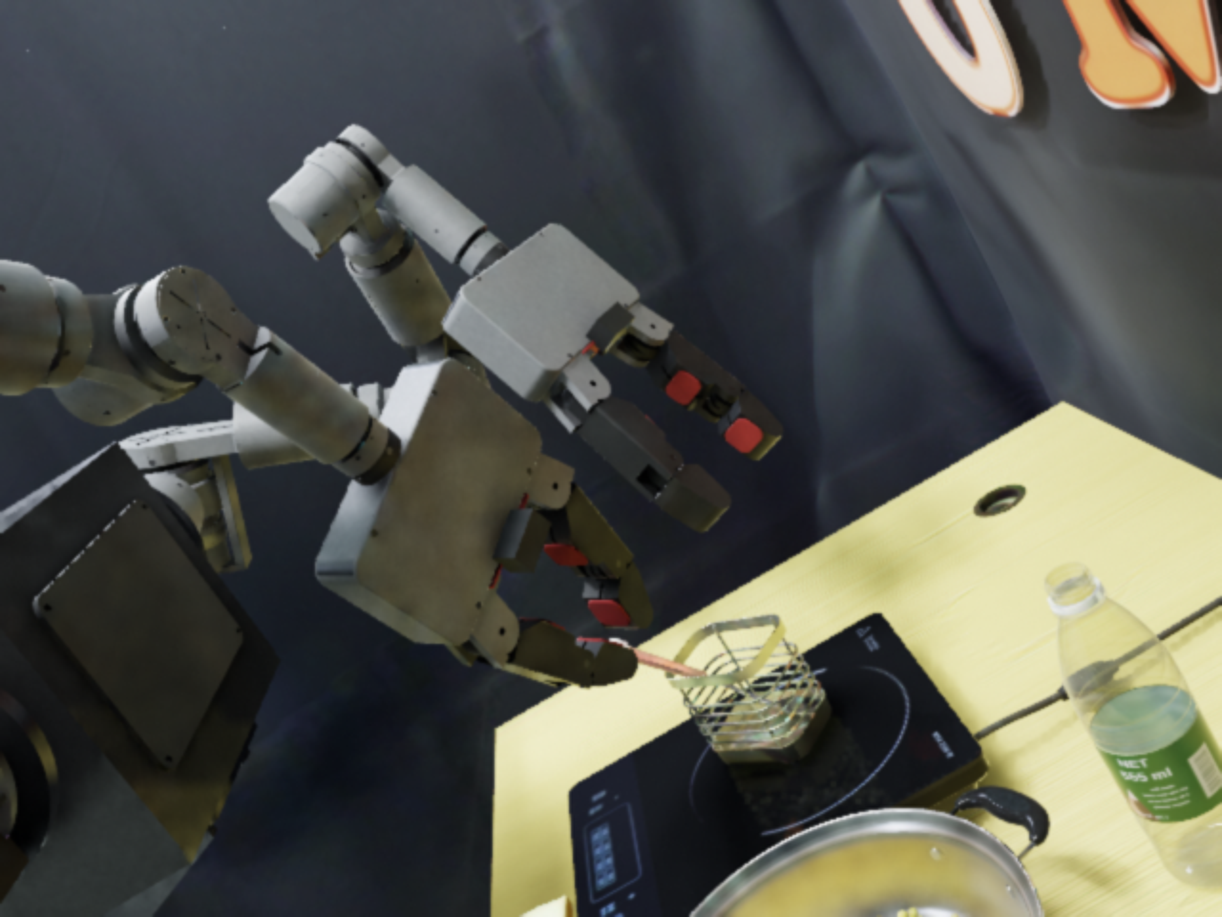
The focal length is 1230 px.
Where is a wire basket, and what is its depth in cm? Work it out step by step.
Location: (745, 738)
Opposite edges: (707, 624), (797, 762)
Size in the image = sqrt((797 - 707)^2 + (762 - 624)^2) = 165 px
Real size: about 14.3 cm
Depth = focal length * real size / size in the image = 1230 * 14.3 / 165 = 106.6 cm
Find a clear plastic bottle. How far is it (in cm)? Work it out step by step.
Location: (1137, 673)
Opposite edges: (1096, 748), (1195, 697)
Size in the image = sqrt((1195 - 1096)^2 + (748 - 697)^2) = 111 px
Real size: about 6.4 cm
Depth = focal length * real size / size in the image = 1230 * 6.4 / 111 = 70.9 cm
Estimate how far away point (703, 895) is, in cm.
92.8
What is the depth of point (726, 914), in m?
0.866
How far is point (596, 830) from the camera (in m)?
1.089
